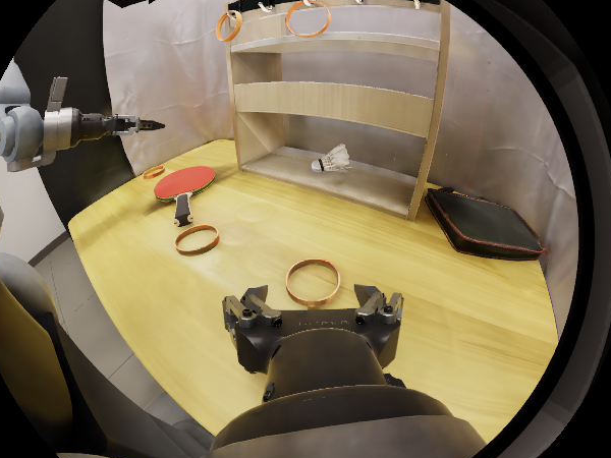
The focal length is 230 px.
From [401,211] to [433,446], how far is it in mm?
388

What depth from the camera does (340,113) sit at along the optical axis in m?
0.332

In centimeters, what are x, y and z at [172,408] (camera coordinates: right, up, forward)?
(-38.4, -53.0, 44.5)

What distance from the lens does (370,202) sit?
0.396m

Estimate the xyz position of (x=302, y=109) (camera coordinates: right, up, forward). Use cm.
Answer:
(-0.3, 20.7, 36.0)

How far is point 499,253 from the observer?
0.946 ft

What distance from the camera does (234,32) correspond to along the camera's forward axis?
0.914 ft

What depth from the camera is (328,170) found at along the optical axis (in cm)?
48.2

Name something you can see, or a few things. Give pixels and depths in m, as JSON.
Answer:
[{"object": "black case", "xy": [503, 226], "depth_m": 0.332}, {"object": "orange ring", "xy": [232, 36], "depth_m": 0.287}, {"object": "wooden rack", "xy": [387, 109], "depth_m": 0.291}, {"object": "white shuttlecock", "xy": [341, 154], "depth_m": 0.446}, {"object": "red table tennis paddle", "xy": [171, 188], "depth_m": 0.434}]

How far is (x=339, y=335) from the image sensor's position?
0.273 ft

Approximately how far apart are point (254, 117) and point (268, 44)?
196mm

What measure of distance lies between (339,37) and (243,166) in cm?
35.5

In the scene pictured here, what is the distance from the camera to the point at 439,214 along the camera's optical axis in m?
0.369

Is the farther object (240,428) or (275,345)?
(275,345)

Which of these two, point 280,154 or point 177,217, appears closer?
point 177,217

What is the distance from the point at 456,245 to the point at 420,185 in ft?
0.376

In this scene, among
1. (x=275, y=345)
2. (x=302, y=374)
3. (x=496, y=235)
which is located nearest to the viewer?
(x=302, y=374)

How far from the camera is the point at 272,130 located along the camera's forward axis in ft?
1.839
